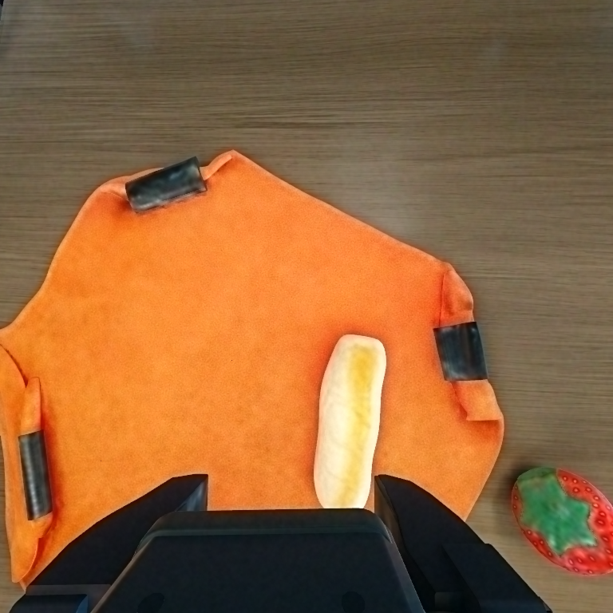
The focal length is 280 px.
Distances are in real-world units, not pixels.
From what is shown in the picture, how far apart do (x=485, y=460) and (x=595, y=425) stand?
0.07 meters

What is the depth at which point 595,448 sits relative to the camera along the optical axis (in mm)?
162

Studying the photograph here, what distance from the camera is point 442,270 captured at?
0.569 ft

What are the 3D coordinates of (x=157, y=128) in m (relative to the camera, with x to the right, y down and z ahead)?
(-0.104, -0.124, 0.196)

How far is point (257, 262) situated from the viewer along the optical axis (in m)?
0.18

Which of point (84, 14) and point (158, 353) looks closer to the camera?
point (158, 353)

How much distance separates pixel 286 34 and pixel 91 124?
0.15 meters

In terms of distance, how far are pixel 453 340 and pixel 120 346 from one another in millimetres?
203

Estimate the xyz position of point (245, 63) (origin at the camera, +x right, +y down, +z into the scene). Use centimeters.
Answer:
(-4.3, -17.2, 19.9)

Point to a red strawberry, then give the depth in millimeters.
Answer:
(569, 512), 130 millimeters

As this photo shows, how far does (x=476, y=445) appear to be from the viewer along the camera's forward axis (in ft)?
0.53

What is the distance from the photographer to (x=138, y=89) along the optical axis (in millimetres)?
200

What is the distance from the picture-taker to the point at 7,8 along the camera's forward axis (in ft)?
0.70

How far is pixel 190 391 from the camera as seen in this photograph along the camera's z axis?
17.3 cm

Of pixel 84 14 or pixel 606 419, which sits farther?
pixel 84 14

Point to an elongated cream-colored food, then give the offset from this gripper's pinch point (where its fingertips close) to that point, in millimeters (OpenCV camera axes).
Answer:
(357, 363), offset (32, -35, 57)

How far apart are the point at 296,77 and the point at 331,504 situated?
267 millimetres

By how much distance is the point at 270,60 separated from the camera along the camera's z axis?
198mm
